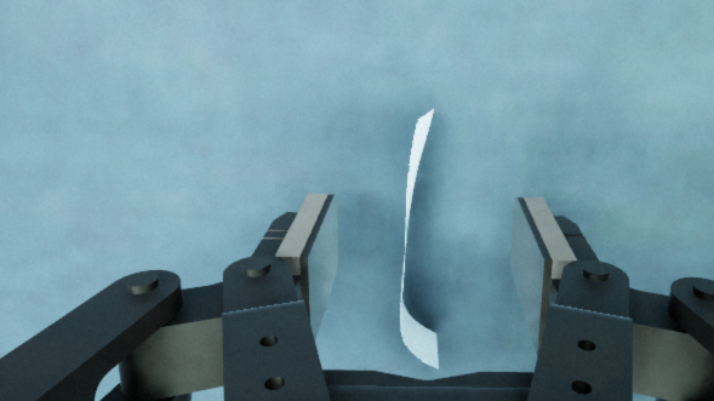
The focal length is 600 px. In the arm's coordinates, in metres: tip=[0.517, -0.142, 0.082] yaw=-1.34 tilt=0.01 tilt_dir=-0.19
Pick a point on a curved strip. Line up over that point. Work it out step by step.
Curved strip: pixel (420, 343)
Where the gripper would land: (424, 206)
Offset right in the picture ≈ -0.001 m
Offset up in the picture ≈ -0.038 m
Picture right, in the arm's axes = (cos(yaw), sin(yaw)) = (cos(-1.34), sin(-1.34)) = (0.229, -0.973)
Picture up, in the arm's axes = (-sin(yaw), cos(yaw)) = (0.973, 0.229)
Move = offset right × picture right + offset up × picture up = -0.001 × (0.229, -0.973) + (-0.038) × (0.973, 0.229) = (-0.037, -0.008) m
Goal = tip + move = (0.517, -0.142) + (-0.037, -0.008) = (0.480, -0.150) m
Length of the move = √((-0.037)² + (-0.008)²) = 0.038 m
Lined up before the move (within 0.02 m)? 0.038 ≥ 0.02, so no
